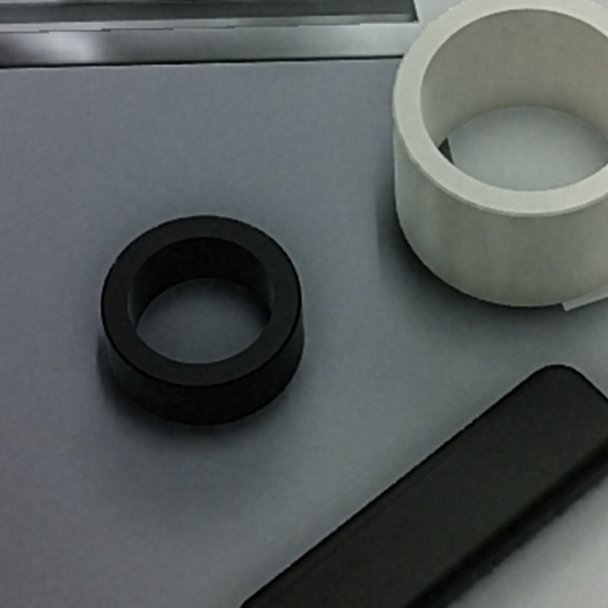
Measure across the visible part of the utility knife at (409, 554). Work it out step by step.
True size ≈ 2.6 cm
Endpoints: (368, 502), (444, 598)
Size in pixels = √((444 - 368)² + (598 - 502)²) = 122 px
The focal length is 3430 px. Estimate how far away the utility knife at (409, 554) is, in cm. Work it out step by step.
Distance = focal length · true size / size in pixels = 3430 · 2.6 / 122 = 73.1 cm
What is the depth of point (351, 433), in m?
0.755
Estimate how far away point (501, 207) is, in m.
0.738
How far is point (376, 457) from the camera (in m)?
0.752
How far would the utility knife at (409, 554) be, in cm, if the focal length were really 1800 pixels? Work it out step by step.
Distance = focal length · true size / size in pixels = 1800 · 2.6 / 122 = 38.4 cm
